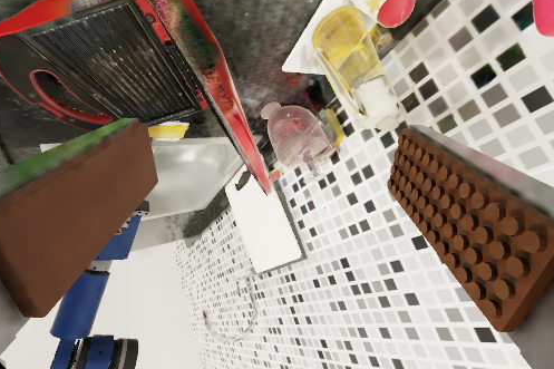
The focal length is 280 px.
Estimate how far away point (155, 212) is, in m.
1.056
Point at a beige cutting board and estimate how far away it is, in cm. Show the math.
Location: (266, 226)
Opposite edges: (242, 167), (279, 265)
Size in the image = √((279 - 242)² + (265 - 167)²) = 105 px
Physical size ≈ 32.8 cm
Distance = focal length · physical size / size in the image = 280 · 32.8 / 105 = 87.5 cm
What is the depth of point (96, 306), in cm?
39.0
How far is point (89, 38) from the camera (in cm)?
29.9
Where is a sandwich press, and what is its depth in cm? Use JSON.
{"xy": [137, 41], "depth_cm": 31.9}
